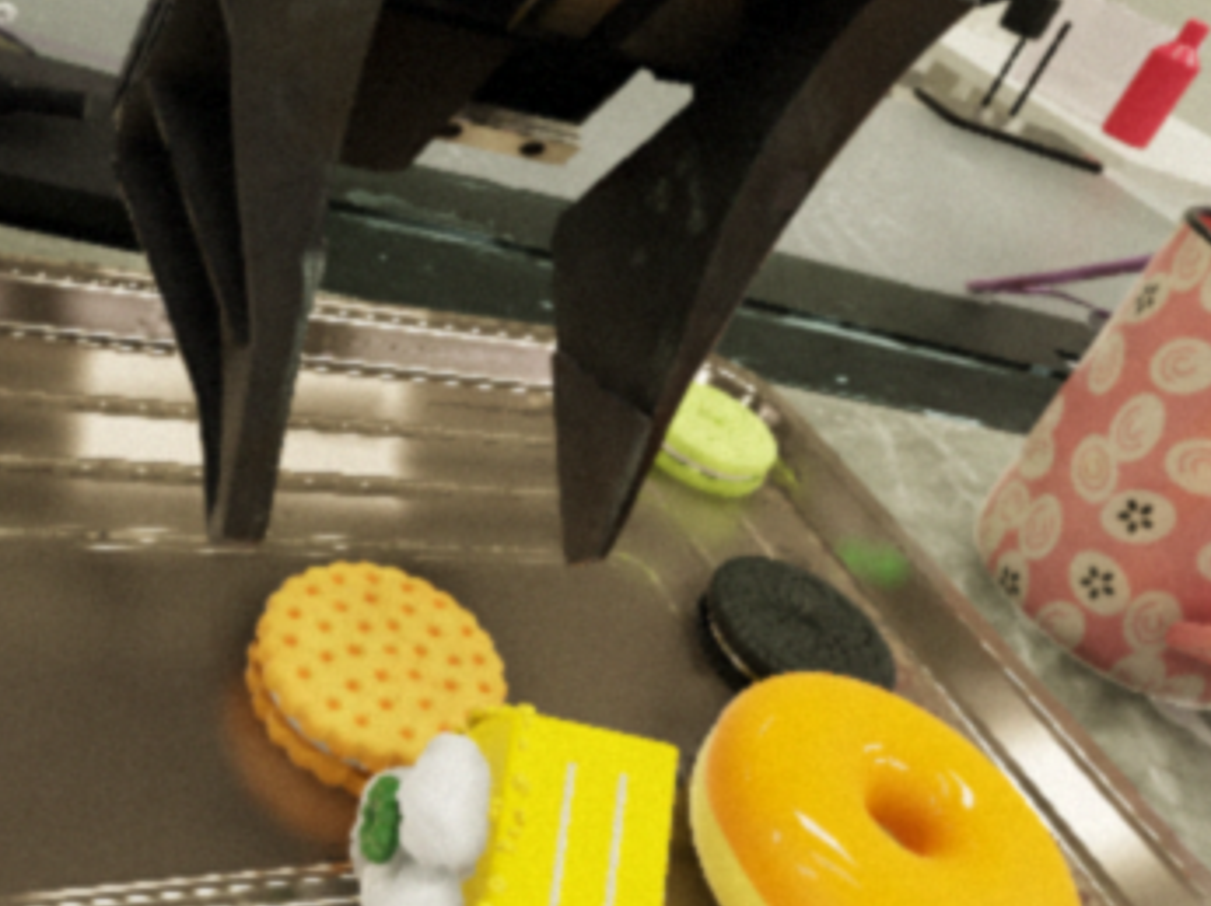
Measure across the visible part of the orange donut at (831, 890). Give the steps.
Actual size: about 6.6 cm
Edges: (693, 829), (1046, 829)
Apparent size = 1046 - 693 = 353 px
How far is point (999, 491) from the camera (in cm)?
35.8
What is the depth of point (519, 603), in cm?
26.4
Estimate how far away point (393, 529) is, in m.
0.27
